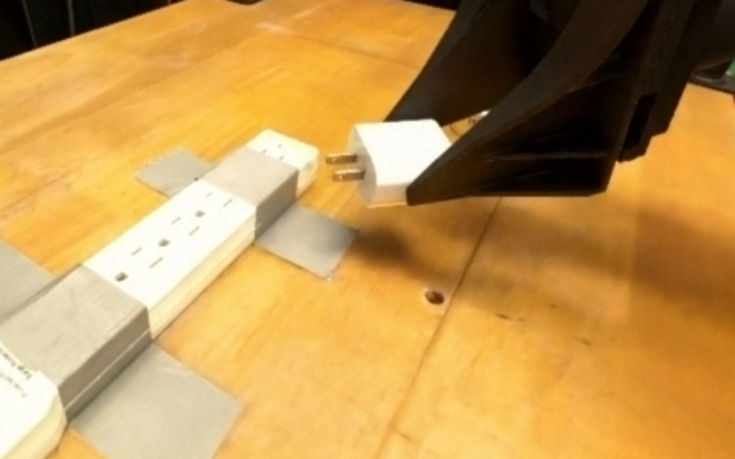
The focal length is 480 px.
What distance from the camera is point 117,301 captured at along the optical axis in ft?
0.62

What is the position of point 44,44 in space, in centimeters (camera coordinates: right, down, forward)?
(-39.3, -22.5, 48.1)

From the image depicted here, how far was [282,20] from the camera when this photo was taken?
0.57 m

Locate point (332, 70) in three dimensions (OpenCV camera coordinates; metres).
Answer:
(-0.046, -0.163, 0.481)

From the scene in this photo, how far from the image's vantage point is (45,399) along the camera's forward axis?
0.506 feet

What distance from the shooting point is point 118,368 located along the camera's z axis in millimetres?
191

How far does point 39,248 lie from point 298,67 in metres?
0.32

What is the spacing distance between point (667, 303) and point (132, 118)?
0.36 m

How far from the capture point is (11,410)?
14.7 centimetres

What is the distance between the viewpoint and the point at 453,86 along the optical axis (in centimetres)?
25.7

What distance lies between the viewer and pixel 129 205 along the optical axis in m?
0.27

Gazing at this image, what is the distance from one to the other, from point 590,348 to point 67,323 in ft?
0.79

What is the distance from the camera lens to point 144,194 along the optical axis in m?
0.28
